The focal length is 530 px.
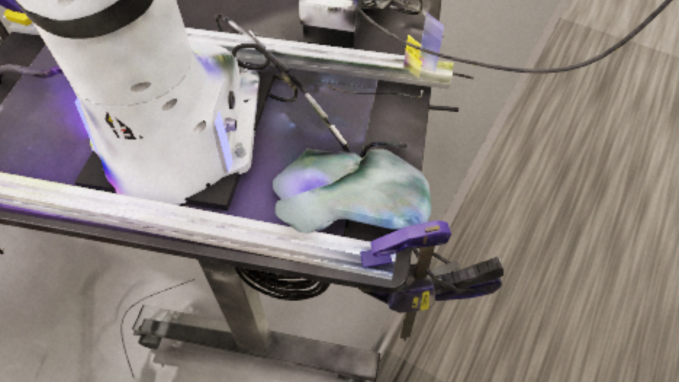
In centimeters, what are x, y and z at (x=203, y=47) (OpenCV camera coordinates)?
(-15.0, -15.9, 58.2)

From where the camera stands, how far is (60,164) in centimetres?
60.8

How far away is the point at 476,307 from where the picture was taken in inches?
57.17

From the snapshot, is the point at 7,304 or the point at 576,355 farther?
the point at 7,304

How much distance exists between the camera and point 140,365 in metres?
1.372

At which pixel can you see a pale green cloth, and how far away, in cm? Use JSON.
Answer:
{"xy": [335, 188], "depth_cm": 54.0}

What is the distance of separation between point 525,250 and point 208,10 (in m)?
1.163

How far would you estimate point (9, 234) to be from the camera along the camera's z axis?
1589mm

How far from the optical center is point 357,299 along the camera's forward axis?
4.811 ft

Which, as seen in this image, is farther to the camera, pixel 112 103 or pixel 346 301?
pixel 346 301

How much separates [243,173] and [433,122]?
1.326 meters

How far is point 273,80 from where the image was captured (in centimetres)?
68.0

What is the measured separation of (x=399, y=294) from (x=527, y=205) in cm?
119.8

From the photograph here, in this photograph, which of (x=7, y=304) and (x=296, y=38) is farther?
(x=7, y=304)

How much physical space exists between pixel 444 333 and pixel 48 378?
3.318ft

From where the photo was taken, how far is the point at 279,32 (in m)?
0.749

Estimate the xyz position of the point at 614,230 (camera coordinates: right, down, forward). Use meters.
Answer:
(0.839, 0.119, 1.586)

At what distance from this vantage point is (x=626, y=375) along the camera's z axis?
4.418 feet
